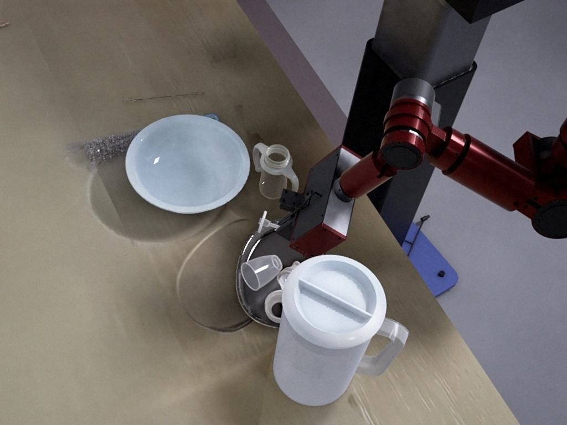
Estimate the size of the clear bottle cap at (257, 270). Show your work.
Physical span ≈ 6.6 cm
Opposite edges: (244, 280), (278, 257)
Apparent span = √((278 − 244)² + (280 − 257)²) = 41 px
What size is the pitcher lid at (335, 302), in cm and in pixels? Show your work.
Physical span ≈ 13.4 cm
Opposite edges: (282, 302), (385, 302)
Apparent span = 385 − 282 = 103 px
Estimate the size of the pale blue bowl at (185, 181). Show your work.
Physical span ≈ 20.4 cm
Opposite edges: (125, 164), (249, 164)
Apparent span = 249 − 125 = 124 px
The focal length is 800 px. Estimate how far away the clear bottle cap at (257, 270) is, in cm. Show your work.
Depth = focal length × physical span / apparent span = 800 × 6.6 / 41 = 128.8 cm
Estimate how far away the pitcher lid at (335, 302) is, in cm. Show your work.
Depth = focal length × physical span / apparent span = 800 × 13.4 / 103 = 104.1 cm
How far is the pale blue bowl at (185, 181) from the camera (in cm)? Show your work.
Depth = focal length × physical span / apparent span = 800 × 20.4 / 124 = 131.6 cm
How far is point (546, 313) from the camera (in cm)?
217.1
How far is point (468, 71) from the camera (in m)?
1.539
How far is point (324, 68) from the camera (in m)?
2.605
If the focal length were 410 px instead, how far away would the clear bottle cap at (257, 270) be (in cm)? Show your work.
Depth = focal length × physical span / apparent span = 410 × 6.6 / 41 = 66.0 cm
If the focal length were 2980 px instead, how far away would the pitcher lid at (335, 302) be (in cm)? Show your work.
Depth = focal length × physical span / apparent span = 2980 × 13.4 / 103 = 387.7 cm
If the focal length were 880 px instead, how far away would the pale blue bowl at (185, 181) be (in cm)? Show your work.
Depth = focal length × physical span / apparent span = 880 × 20.4 / 124 = 144.8 cm
